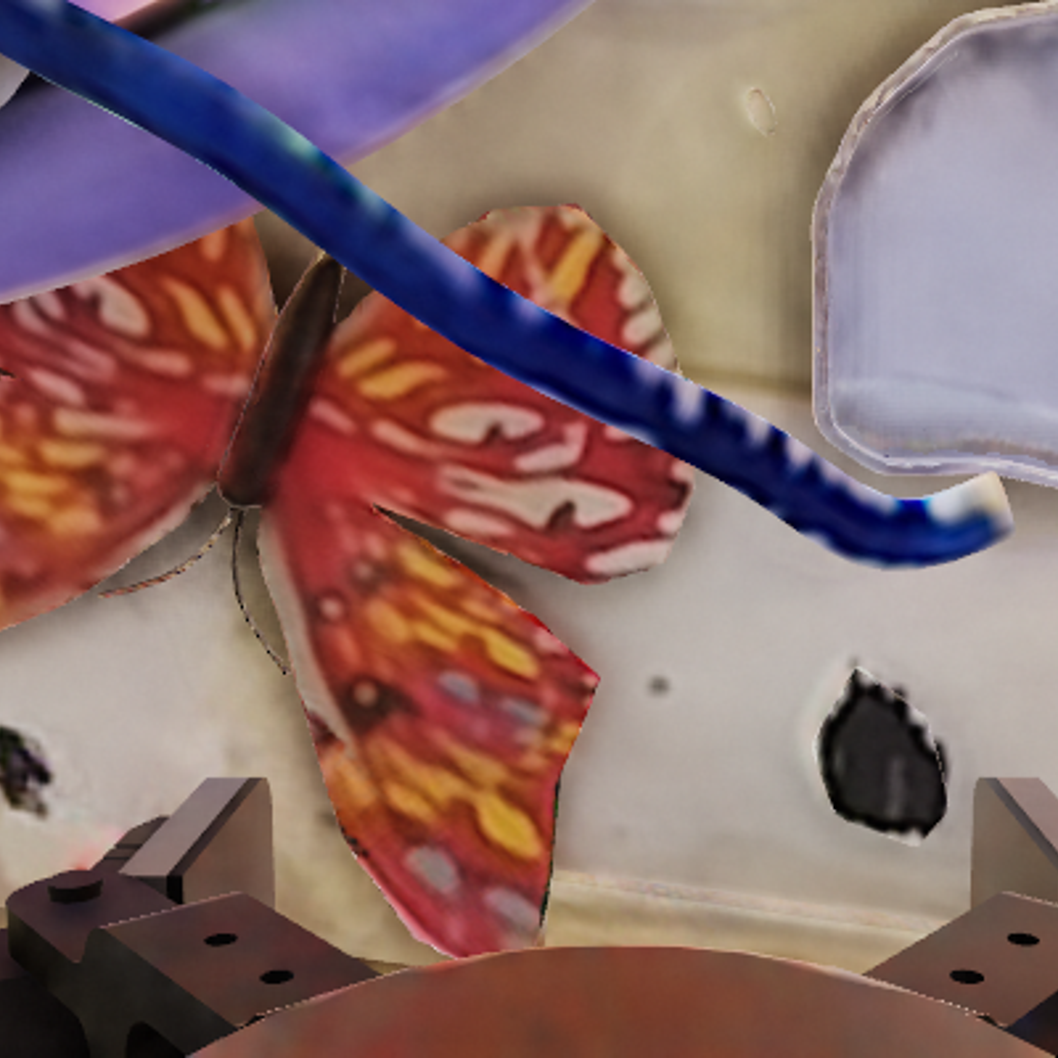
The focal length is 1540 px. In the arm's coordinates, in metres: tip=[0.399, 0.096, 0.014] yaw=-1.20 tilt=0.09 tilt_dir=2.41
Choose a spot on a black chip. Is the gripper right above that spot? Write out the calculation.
Black chip: at (882, 739)
Where the gripper would land: (656, 681)
Offset right in the picture ≈ 0.039 m
Offset up in the picture ≈ -0.008 m
Picture right, in the arm's axes = (cos(yaw), sin(yaw)) = (cos(-1.20), sin(-1.20)) = (0.362, -0.932)
Picture up, in the arm's axes = (-sin(yaw), cos(yaw)) = (0.932, 0.362)
Move = offset right * picture right + offset up * picture up = 0.039 * (0.362, -0.932) + (-0.008) * (0.932, 0.362) = (0.007, -0.039) m
New position = tip + move = (0.399, 0.096) + (0.007, -0.039) = (0.406, 0.057) m
Length of the move = sqrt(0.007^2 + (-0.039)^2) = 0.040 m
Lined up (within 0.02 m)? 0.040 >= 0.02, so no
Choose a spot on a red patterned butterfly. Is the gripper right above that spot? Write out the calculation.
Red patterned butterfly: at (122, 419)
Where the gripper would land: (656, 681)
Offset right in the picture ≈ -0.091 m
Offset up in the picture ≈ 0.046 m
Picture right, in the arm's axes = (cos(yaw), sin(yaw)) = (cos(-1.20), sin(-1.20)) = (0.362, -0.932)
Picture up, in the arm's axes = (-sin(yaw), cos(yaw)) = (0.932, 0.362)
Move = offset right * picture right + offset up * picture up = -0.091 * (0.362, -0.932) + 0.046 * (0.932, 0.362) = (0.010, 0.101) m
New position = tip + move = (0.399, 0.096) + (0.010, 0.101) = (0.409, 0.197) m
Length of the move = sqrt(0.010^2 + 0.101^2) = 0.101 m
Lined up (within 0.02 m)? 0.101 >= 0.02, so no
